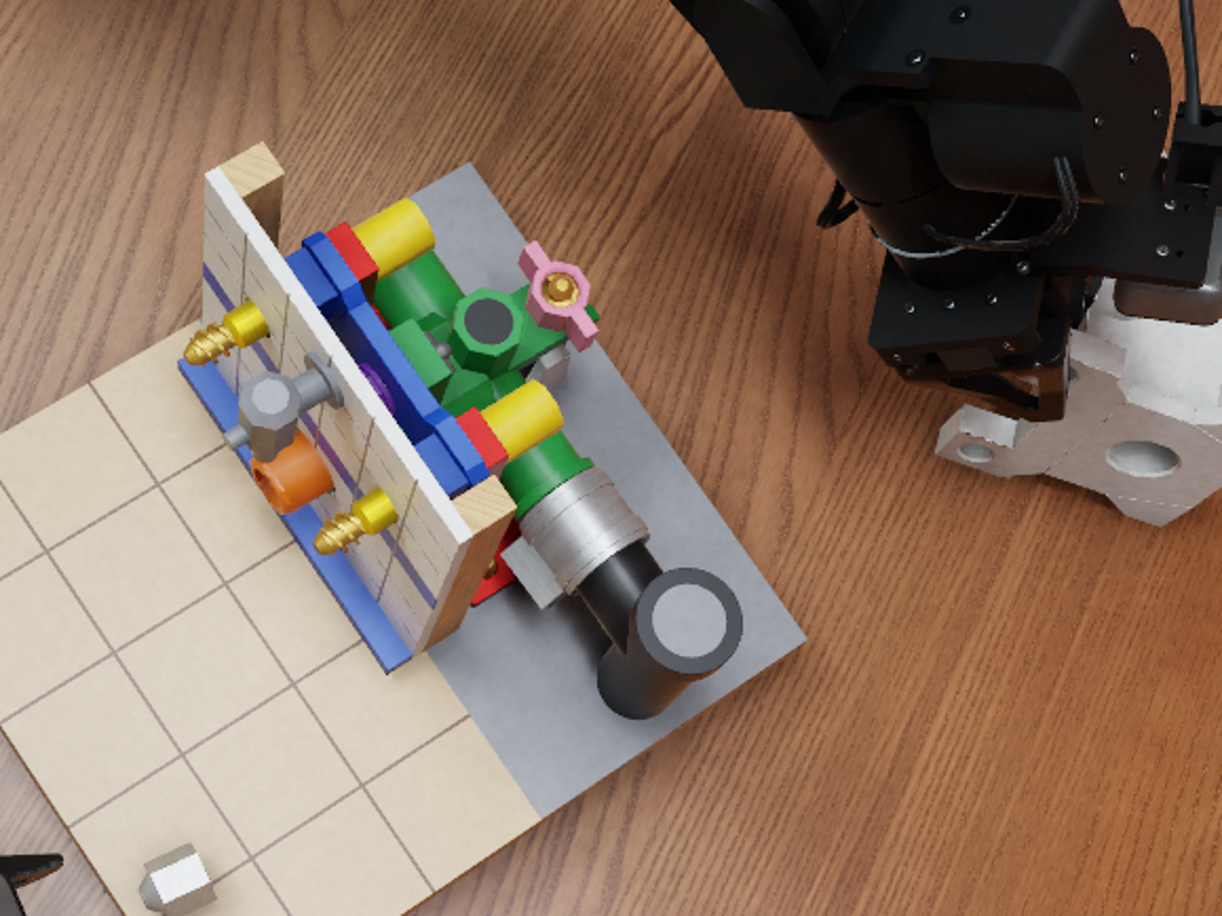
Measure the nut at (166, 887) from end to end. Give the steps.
Real size ~ 2.7 cm
Edge pixels: (143, 899), (206, 869)
Apparent size = sqrt((206 - 143)**2 + (899 - 869)**2) = 70 px
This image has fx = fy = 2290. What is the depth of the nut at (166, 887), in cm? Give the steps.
Depth = focal length * real size / apparent size = 2290 * 2.7 / 70 = 88.3 cm
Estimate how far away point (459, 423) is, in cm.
82.3
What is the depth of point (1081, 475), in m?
1.01
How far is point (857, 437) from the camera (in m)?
1.03
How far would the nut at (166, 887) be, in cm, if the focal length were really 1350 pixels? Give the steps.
Depth = focal length * real size / apparent size = 1350 * 2.7 / 70 = 52.1 cm
